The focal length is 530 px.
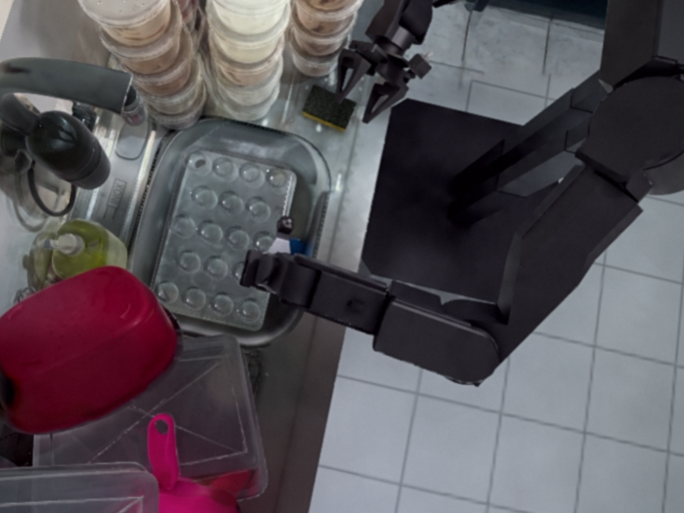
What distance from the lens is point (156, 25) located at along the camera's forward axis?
67.2cm

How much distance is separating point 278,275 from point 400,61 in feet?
1.273

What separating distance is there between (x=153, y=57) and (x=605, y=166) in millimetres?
608

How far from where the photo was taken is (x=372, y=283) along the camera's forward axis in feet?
2.624

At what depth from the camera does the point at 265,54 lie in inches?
31.01

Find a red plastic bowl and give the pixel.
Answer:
[40,387]

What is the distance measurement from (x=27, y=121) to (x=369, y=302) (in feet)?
1.673

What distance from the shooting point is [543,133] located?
4.114 ft

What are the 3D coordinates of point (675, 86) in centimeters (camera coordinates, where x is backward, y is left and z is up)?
(-66.4, -39.0, 20.1)

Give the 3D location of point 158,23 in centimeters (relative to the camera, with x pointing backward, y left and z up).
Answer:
(-67.2, 24.2, 30.8)

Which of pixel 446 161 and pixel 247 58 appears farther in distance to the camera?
pixel 446 161

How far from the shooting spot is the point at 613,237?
0.733m

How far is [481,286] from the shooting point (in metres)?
1.732

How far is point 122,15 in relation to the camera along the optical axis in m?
0.623

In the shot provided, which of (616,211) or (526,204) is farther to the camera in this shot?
(526,204)

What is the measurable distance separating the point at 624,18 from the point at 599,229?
0.294 metres

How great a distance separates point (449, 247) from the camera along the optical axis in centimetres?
173.3

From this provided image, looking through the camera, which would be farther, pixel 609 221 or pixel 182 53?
pixel 182 53
